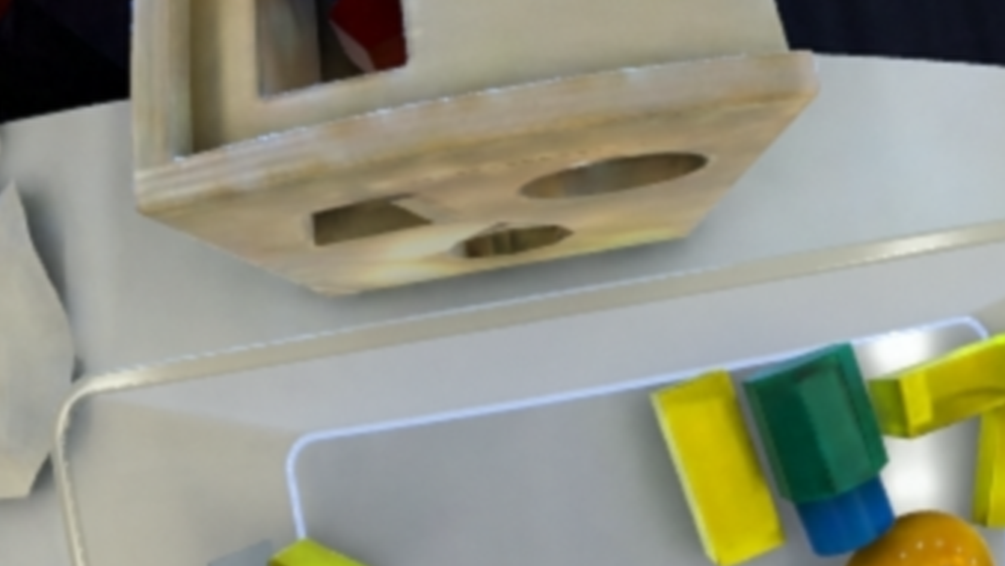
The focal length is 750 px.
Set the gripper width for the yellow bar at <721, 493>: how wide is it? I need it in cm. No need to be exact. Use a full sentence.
The yellow bar at <721, 493> has a width of 3 cm.
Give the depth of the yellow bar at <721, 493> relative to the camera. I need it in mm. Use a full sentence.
From the viewpoint of this photo, the yellow bar at <721, 493> is 244 mm away.
